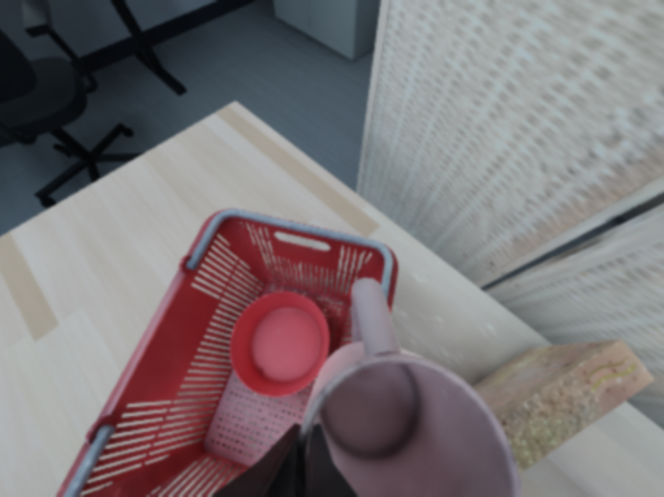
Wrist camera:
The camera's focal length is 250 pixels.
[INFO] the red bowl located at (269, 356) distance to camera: 12.9 inches
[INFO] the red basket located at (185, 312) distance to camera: 9.6 inches
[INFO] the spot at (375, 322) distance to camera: 4.2 inches
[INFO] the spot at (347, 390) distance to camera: 7.1 inches
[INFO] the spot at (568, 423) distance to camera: 8.0 inches
